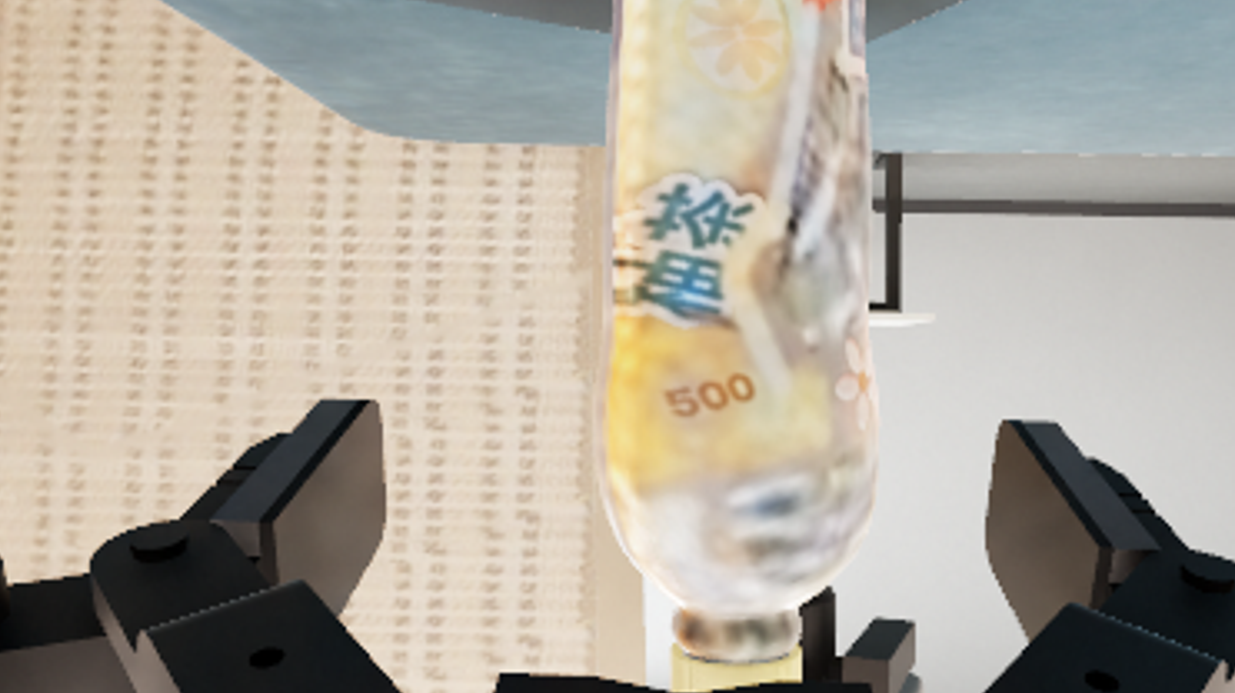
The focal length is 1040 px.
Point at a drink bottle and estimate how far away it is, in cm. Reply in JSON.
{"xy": [684, 384], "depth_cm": 20.8}
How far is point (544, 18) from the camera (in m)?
0.44
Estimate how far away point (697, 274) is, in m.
0.21
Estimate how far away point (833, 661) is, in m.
0.60
